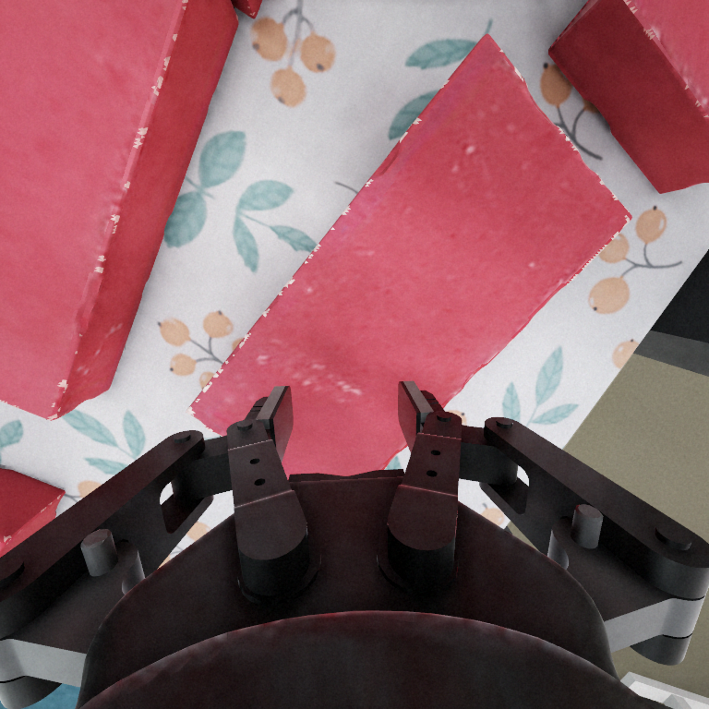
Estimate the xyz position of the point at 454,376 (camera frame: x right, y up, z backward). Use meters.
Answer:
(0.057, -0.012, -0.184)

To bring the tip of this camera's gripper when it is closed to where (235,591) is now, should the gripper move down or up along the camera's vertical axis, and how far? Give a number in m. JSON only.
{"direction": "down", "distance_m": 0.017}

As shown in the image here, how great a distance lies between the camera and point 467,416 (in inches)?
9.70

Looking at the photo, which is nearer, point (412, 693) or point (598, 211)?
point (412, 693)

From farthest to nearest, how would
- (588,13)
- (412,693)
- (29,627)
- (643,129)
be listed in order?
(643,129)
(588,13)
(29,627)
(412,693)

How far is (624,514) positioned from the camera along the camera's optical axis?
0.07 meters

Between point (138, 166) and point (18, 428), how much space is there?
8.49 inches

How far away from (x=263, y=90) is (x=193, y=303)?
0.13m

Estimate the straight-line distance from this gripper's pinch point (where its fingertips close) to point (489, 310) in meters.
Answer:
0.09

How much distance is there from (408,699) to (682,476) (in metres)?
1.68

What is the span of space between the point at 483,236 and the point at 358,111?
106mm

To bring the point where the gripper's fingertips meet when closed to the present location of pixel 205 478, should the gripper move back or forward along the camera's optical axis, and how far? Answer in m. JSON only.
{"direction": "back", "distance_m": 0.050}

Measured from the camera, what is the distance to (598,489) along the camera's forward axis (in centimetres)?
7.6

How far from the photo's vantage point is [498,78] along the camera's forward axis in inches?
5.70

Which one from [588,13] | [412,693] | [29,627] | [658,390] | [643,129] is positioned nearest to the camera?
[412,693]

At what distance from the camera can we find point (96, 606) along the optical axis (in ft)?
0.20

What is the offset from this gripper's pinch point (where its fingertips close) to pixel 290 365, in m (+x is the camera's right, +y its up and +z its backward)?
(-0.031, 0.018, -0.024)

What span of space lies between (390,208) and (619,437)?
1340 mm

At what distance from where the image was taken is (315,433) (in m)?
0.19

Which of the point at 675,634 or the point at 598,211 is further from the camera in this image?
the point at 598,211

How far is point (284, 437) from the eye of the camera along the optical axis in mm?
137

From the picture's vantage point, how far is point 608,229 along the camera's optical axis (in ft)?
0.54

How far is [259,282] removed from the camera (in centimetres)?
21.2

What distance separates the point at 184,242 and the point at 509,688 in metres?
0.24

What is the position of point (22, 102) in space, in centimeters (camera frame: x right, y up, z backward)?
(-14.4, 10.9, -14.0)

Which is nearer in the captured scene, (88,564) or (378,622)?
(378,622)

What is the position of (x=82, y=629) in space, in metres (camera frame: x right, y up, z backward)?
(-0.047, -0.048, -0.056)
